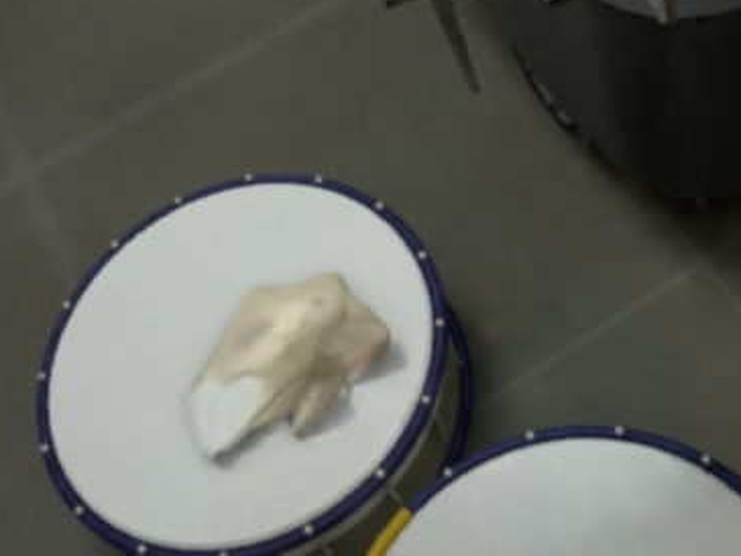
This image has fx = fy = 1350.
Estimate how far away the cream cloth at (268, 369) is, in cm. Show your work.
Actual size ≈ 19.3 cm
Edge pixels: (195, 438), (350, 293)
Size in the image = √((350 - 195)² + (438 - 293)²) = 212 px
Distance from the camera = focal length · actual size / size in the image = 1350 · 19.3 / 212 = 122.9 cm
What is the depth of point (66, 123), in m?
1.712
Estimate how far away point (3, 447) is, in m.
1.456
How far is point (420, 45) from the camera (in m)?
1.682
